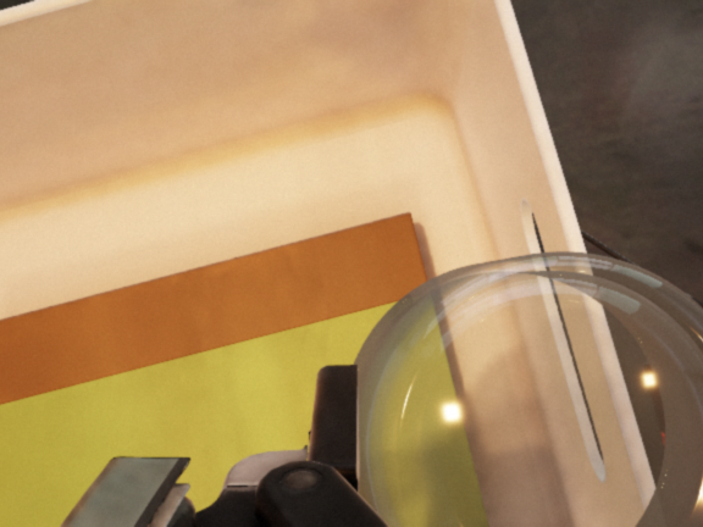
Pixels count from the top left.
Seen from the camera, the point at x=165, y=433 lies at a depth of 15.6 inches.
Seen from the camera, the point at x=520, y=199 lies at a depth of 13.0 inches.
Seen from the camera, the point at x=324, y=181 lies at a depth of 17.5 inches.
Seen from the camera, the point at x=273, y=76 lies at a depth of 15.3 inches.
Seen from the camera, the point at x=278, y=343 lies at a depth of 15.6 inches.
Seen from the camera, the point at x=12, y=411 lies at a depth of 15.9 inches.
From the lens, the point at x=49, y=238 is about 17.9 inches away.
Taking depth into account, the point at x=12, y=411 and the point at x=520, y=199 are 9.3 inches apart.
